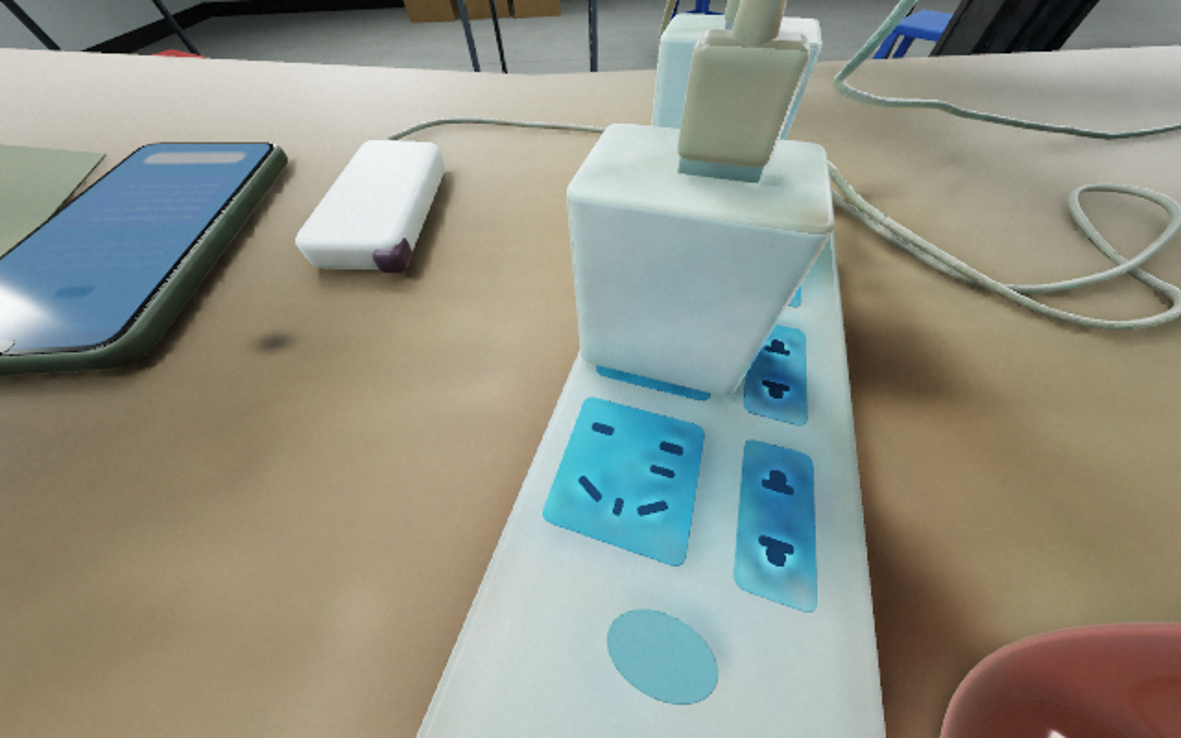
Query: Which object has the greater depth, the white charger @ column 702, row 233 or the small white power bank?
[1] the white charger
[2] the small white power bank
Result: [2] the small white power bank
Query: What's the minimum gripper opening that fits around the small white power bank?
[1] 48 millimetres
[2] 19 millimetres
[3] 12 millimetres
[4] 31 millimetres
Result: [1] 48 millimetres
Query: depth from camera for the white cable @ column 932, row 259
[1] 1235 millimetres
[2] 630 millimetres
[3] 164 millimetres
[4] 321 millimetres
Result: [3] 164 millimetres
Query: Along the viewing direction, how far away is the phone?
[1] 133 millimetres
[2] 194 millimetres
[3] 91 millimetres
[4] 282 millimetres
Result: [1] 133 millimetres
